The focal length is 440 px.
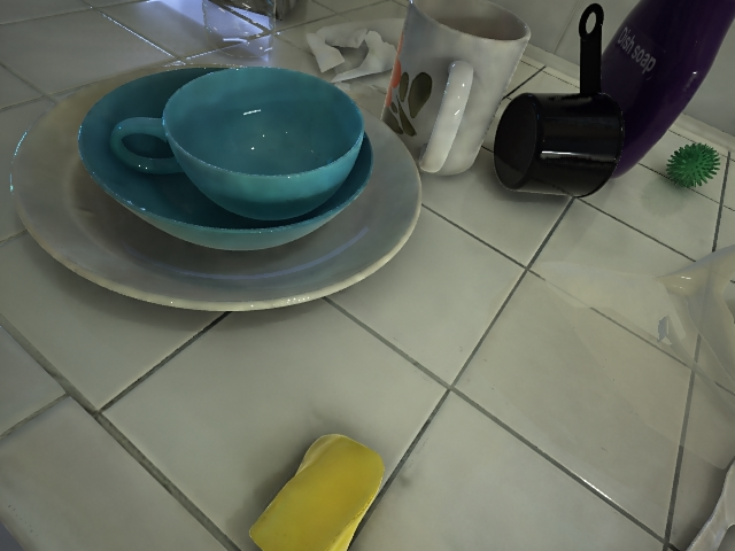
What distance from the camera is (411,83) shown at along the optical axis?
11.55 inches

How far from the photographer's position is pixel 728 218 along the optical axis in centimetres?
38.2

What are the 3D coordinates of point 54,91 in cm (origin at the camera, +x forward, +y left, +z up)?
(31.1, 22.3, 13.1)

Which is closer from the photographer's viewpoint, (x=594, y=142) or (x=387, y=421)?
(x=387, y=421)

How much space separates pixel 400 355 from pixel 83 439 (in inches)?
5.56

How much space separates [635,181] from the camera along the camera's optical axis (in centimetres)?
39.1

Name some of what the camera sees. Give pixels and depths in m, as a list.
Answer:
- black scooper (577, 138): 0.292 m
- green spiky ball (695, 165): 0.381 m

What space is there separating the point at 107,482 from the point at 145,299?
0.229 feet

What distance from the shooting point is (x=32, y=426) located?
0.554ft

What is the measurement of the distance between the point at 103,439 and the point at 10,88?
10.80 inches

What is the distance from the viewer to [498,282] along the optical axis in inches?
10.78

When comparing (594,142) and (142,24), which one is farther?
(142,24)

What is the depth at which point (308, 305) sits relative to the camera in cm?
23.4

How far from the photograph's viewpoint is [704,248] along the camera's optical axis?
0.34 metres

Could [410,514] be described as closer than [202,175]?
Yes

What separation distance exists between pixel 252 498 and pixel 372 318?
0.341 feet

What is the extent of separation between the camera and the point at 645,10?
1.041 feet

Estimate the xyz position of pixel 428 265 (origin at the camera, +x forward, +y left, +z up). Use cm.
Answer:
(27.1, -3.8, 0.6)
